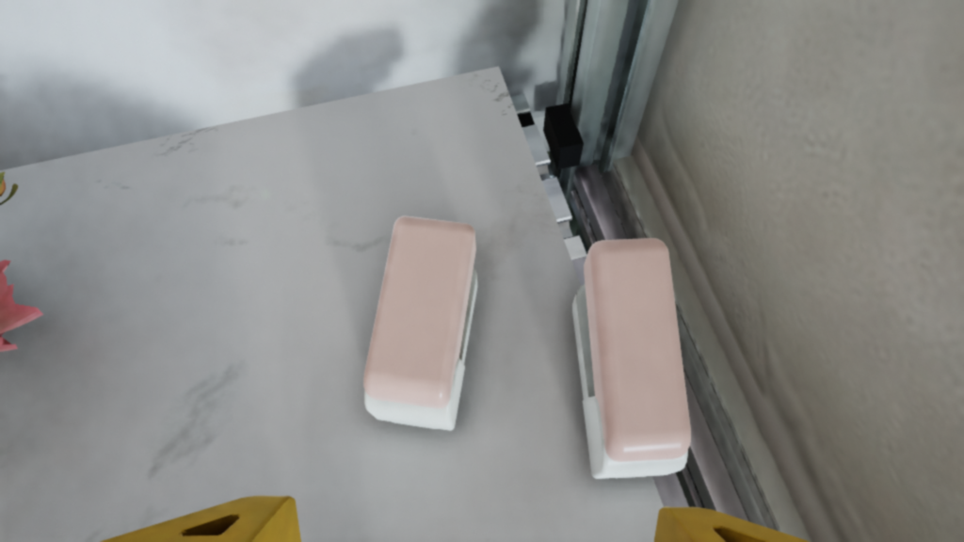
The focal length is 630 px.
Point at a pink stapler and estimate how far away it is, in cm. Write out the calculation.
Position in the image: (441, 311)
Endpoints: (406, 424), (437, 220)
Apparent size = √((437 - 406)² + (424 - 220)²) = 206 px
True size ≈ 6.2 cm
Distance = focal length × true size / apparent size = 630 × 6.2 / 206 = 19.0 cm
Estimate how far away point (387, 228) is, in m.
0.24
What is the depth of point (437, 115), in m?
0.26
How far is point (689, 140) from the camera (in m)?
0.26
